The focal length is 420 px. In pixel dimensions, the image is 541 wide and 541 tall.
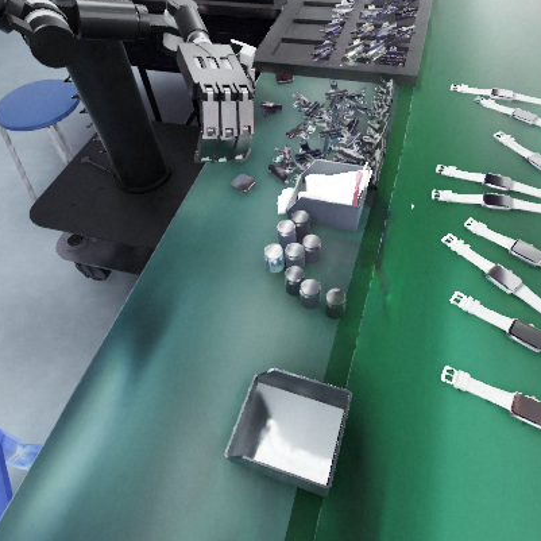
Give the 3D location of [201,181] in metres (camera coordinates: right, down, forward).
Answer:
(-0.137, -0.178, 0.829)

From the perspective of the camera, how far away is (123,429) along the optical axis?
563 mm

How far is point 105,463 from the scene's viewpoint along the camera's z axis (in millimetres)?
541

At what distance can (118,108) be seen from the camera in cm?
111.9

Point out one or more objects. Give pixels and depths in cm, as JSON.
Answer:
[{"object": "white watch", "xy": [521, 329], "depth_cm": 59.2}, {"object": "grey bin", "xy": [339, 215], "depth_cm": 70.3}, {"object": "stool", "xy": [37, 109], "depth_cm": 155.3}]

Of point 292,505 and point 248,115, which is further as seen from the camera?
point 248,115

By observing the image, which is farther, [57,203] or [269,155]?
[57,203]

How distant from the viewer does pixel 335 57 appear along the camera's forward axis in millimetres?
1009

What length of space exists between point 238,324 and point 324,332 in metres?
0.129

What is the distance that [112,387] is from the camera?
598 millimetres

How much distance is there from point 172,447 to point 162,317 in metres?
0.192

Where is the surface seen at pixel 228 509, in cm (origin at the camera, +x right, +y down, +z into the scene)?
(-4.8, 27.5, 50.1)

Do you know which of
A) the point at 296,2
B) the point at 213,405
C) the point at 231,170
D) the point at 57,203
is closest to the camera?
the point at 213,405

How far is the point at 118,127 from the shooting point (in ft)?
3.808

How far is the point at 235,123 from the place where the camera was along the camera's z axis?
71.9 centimetres

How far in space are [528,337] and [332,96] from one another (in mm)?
648

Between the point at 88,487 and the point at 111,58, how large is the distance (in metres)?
0.952

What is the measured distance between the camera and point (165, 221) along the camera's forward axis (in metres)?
1.264
